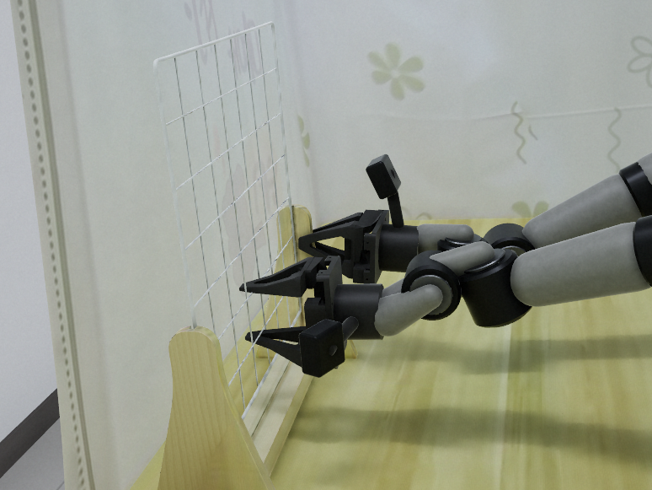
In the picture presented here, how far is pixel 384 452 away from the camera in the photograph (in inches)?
34.88

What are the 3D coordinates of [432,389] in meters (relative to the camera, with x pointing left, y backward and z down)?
(-0.123, -1.004, 0.166)

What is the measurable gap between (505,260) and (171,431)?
1.135 ft

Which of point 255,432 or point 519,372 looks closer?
point 255,432

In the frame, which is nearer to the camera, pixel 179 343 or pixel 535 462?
pixel 179 343

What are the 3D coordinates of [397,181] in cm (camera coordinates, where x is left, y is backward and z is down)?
(-8.3, -101.8, -7.4)

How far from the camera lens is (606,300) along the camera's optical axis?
1.199 meters

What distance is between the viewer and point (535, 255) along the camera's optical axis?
0.808 m

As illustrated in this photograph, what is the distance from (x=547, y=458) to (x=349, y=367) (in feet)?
0.982

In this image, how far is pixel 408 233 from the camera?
1.020m

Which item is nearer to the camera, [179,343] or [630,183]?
[179,343]

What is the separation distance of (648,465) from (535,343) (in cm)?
28.6

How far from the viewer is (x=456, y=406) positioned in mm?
962

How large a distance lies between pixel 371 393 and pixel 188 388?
32.4 centimetres

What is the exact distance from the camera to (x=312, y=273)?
0.881m

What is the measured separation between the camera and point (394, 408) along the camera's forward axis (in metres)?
0.969

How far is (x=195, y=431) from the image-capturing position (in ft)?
2.454
